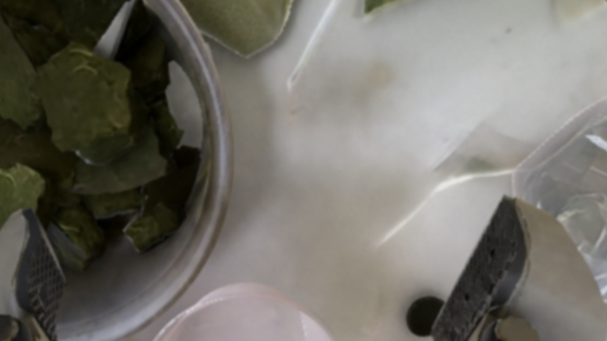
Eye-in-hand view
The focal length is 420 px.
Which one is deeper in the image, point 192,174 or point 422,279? It's point 422,279.
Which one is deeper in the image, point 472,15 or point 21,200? It's point 472,15.
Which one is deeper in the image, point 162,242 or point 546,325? It's point 162,242.
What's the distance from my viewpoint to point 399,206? Roughly 375 mm from the viewpoint.
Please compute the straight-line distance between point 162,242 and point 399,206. Roughly 204 mm in a straight line.
